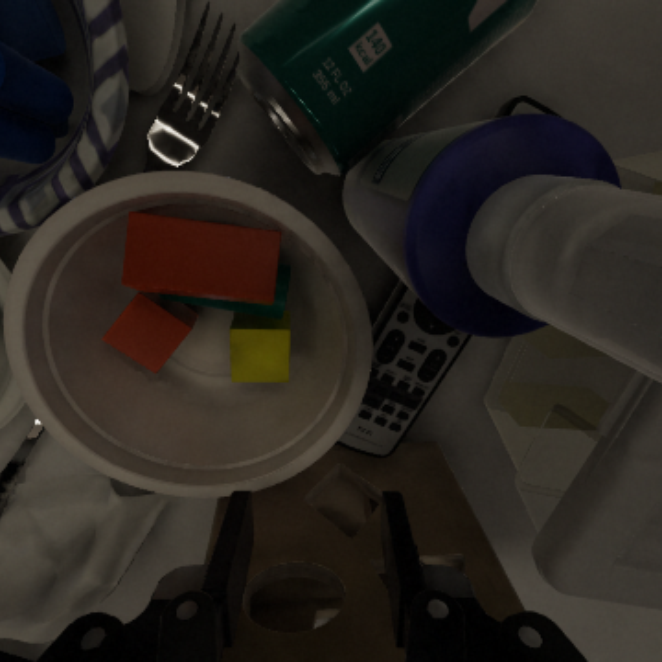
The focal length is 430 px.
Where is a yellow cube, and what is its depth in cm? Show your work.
Position in the image: (260, 337)
Edges: (229, 346), (290, 346)
Apparent size = 290 - 229 = 61 px
Real size ≈ 3.0 cm
Depth = focal length × real size / apparent size = 430 × 3.0 / 61 = 21.1 cm
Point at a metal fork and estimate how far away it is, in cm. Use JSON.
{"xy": [173, 151], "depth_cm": 20.2}
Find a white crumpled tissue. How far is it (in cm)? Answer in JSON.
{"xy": [67, 556], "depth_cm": 27.5}
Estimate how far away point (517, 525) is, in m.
0.324
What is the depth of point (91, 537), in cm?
27.8
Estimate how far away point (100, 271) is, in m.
0.202
